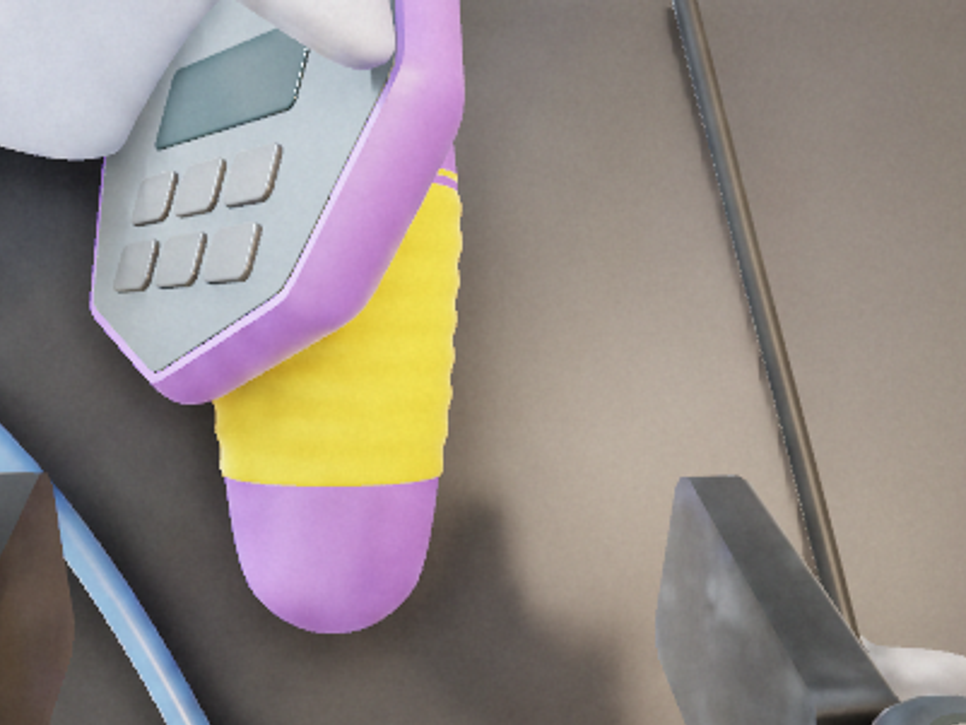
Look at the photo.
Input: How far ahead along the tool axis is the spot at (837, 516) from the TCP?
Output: ~43 mm
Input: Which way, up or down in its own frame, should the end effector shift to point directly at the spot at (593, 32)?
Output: up
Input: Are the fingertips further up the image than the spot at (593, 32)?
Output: no
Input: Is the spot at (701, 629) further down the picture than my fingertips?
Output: yes
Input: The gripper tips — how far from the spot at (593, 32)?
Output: ~100 mm
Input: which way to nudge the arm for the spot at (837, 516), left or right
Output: right
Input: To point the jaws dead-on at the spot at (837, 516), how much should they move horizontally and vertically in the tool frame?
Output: right 73 mm; down 23 mm
